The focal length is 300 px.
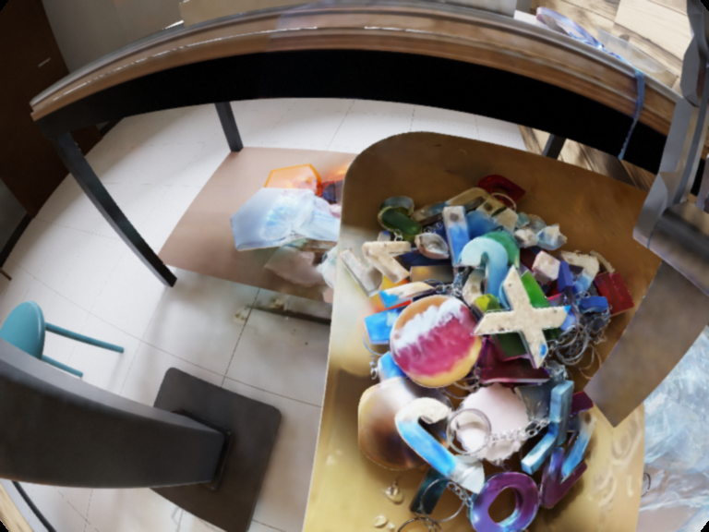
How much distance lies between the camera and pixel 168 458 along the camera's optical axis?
0.451 metres

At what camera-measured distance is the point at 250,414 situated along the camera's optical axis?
0.749m

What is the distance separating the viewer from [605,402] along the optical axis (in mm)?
71

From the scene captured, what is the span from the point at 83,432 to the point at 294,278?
62.3 centimetres

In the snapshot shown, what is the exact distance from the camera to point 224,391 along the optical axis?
0.786m

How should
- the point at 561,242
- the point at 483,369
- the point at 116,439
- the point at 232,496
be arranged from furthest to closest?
the point at 232,496
the point at 116,439
the point at 561,242
the point at 483,369

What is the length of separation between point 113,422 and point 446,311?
51.0cm

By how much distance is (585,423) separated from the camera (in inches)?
5.12

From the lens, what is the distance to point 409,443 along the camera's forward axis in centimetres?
13.2

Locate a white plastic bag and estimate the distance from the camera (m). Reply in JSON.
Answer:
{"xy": [256, 218], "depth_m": 0.863}

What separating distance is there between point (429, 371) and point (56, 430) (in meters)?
0.466

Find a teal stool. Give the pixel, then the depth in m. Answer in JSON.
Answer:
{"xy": [25, 328], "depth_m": 0.447}

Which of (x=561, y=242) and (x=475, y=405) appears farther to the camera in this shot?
(x=561, y=242)

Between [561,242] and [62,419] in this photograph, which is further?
[62,419]

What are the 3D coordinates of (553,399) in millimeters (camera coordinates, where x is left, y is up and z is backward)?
(-111, -74, -130)

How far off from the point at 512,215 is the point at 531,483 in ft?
0.584

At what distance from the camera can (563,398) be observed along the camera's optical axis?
126 millimetres

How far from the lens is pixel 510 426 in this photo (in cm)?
13.2

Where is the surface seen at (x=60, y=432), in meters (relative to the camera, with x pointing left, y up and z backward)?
(0.393, -0.223, -0.216)
